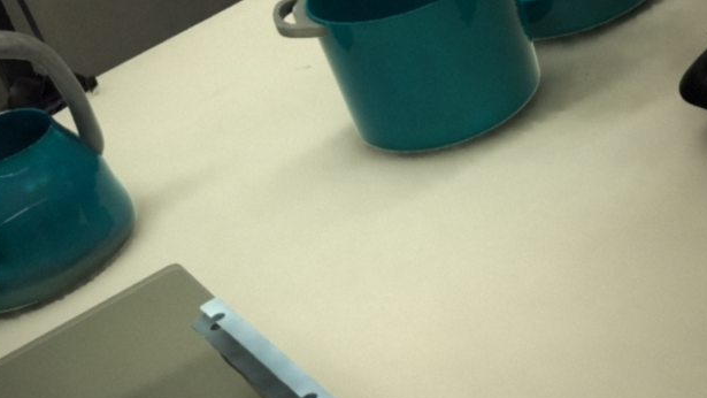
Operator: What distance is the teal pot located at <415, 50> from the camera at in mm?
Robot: 969 millimeters
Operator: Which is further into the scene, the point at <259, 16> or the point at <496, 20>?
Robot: the point at <259, 16>
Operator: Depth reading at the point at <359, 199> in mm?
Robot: 981 millimeters
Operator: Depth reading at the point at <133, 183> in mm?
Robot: 1097 millimeters
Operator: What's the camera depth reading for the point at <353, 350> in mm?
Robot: 848 millimeters
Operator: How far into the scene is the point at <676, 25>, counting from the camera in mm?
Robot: 1041 millimeters
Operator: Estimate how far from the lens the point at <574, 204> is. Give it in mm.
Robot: 900 millimeters
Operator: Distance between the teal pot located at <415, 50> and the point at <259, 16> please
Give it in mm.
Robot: 326 millimeters
